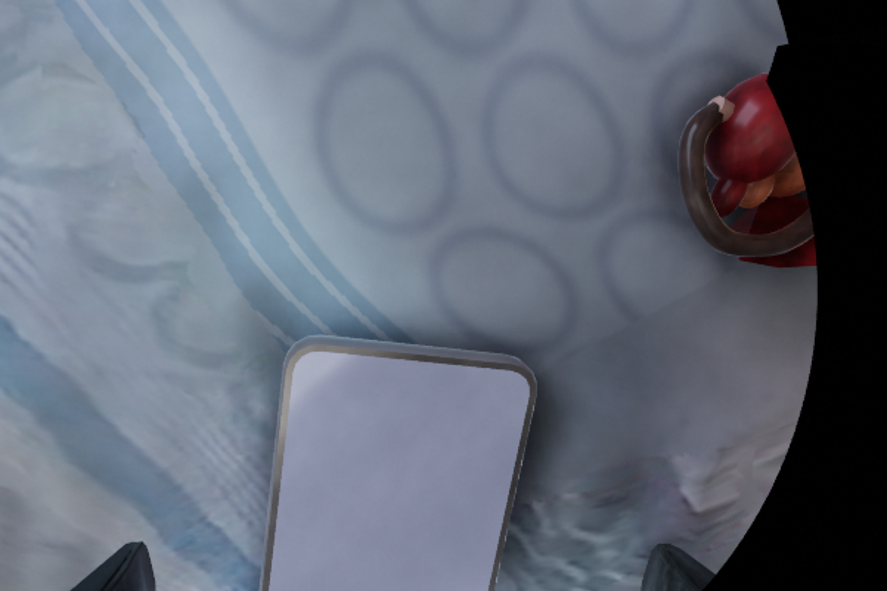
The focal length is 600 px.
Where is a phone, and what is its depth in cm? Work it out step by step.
Pixel: (387, 473)
Edges: (270, 484), (511, 509)
Size in the image = √((511 - 270)² + (509 - 484)²) = 242 px
True size ≈ 7.5 cm
Distance = focal length · true size / size in the image = 600 · 7.5 / 242 = 18.6 cm
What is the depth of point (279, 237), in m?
0.172
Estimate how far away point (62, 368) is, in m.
0.166
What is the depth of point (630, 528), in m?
0.210
